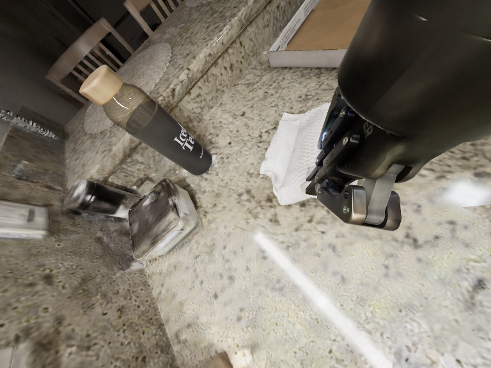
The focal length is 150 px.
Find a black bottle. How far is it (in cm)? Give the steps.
Position in the image: (162, 130)
Endpoints: (147, 146), (172, 117)
Span in the image = √((172 − 147)² + (146 − 117)²) = 38 px
True span ≈ 6.7 cm
Distance = focal length × true span ÷ span in the image = 150 × 6.7 ÷ 38 = 26.4 cm
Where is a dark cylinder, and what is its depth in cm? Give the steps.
Position in the image: (95, 196)
Endpoints: (100, 213), (104, 185)
Span in the image = √((104 − 100)² + (213 − 185)²) = 28 px
True span ≈ 6.6 cm
Distance = focal length × true span ÷ span in the image = 150 × 6.6 ÷ 28 = 35.4 cm
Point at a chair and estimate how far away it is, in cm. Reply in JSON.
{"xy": [59, 69], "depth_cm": 83.0}
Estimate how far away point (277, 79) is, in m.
0.398
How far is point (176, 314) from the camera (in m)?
0.268
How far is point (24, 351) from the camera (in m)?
0.156
